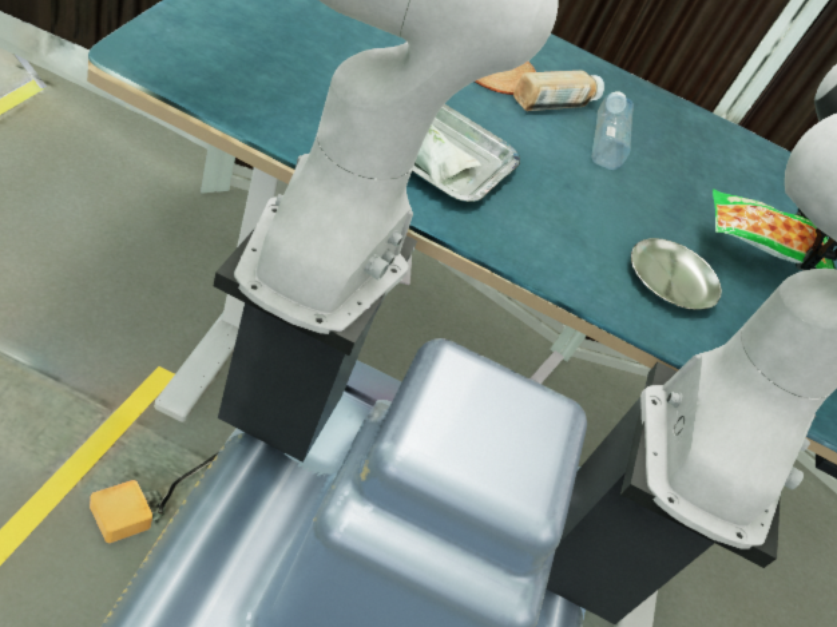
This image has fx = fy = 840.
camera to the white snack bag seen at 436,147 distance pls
Somewhere near 1.16 m.
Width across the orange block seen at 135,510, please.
Probably around 0.12 m.
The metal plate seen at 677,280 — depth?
About 1.19 m.
